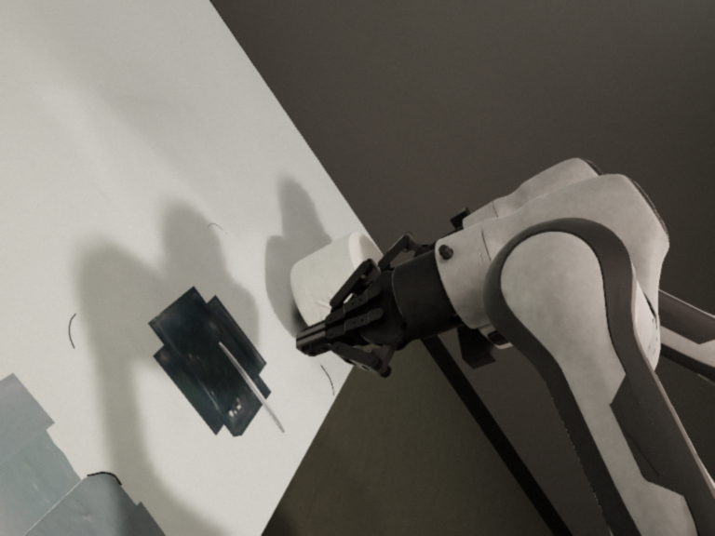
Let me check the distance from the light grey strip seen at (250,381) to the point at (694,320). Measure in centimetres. 49.6 cm
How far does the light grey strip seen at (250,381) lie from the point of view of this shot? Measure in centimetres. 77.5 cm
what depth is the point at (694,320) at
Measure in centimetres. 68.7 cm
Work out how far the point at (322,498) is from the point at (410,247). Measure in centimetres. 139.9 cm
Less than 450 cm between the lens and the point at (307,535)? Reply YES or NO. YES
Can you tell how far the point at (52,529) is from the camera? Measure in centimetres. 48.7 cm
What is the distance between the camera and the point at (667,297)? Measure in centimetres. 69.0 cm
